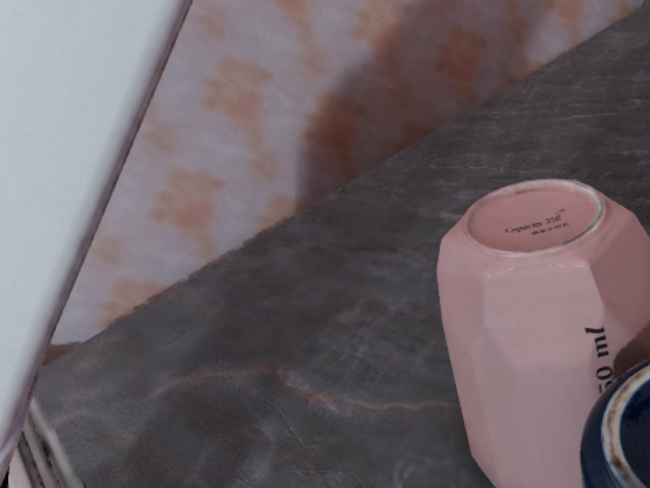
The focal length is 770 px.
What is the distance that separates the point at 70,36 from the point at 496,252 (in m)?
0.161

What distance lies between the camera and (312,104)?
63.0cm

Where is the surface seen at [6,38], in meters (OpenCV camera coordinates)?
(-0.066, -0.042, 0.155)

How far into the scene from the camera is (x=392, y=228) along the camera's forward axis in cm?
52.0

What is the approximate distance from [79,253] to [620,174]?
15.74 inches

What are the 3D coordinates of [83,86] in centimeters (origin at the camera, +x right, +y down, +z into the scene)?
(-5.2, -3.4, 16.3)

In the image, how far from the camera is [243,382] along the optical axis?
16.82 inches

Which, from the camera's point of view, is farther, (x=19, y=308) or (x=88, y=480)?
(x=88, y=480)

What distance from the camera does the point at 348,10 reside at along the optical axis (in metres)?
0.621

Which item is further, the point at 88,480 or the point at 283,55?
the point at 283,55

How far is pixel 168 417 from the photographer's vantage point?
0.420 meters

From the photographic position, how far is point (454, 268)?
0.285m

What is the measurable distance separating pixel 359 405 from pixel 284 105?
304 millimetres

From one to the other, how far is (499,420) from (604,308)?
0.063 m

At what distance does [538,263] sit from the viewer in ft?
0.844

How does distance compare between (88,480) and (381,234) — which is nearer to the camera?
(88,480)

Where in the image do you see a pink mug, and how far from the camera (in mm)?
(550, 304), 259 mm

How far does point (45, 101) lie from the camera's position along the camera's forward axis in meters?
0.162
